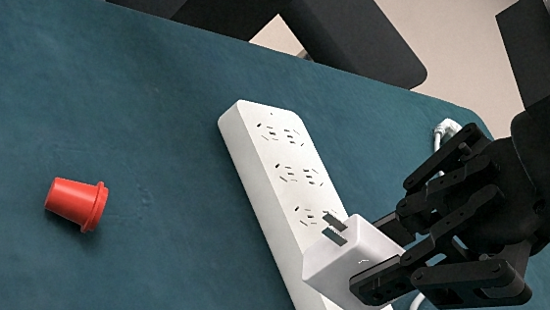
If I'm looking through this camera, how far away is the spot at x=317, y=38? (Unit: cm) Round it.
151
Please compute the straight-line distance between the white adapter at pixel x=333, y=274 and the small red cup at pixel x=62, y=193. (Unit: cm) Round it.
17
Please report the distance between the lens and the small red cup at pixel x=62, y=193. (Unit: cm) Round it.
46
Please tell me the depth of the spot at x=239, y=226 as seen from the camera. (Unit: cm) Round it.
60
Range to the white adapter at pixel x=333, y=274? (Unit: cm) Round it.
46
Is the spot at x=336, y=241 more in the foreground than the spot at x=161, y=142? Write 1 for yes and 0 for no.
1
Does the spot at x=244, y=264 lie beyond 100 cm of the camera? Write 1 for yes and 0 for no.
0
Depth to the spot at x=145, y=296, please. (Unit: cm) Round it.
48
